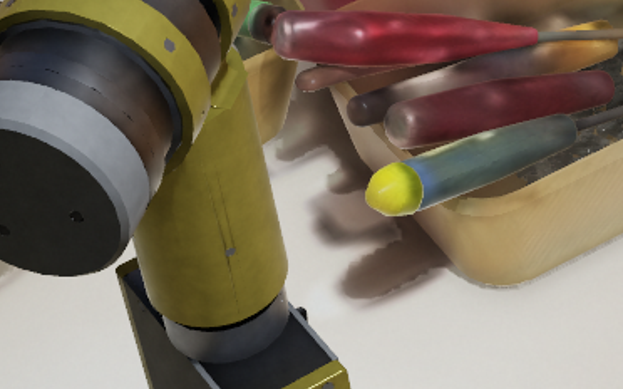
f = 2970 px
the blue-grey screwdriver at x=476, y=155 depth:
1.27 meters
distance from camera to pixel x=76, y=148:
0.82 meters
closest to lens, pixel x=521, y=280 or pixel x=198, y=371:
pixel x=198, y=371
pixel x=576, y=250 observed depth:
1.34 meters
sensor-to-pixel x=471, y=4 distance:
1.42 meters
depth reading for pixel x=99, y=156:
0.82 meters
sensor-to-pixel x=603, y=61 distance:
1.40 meters
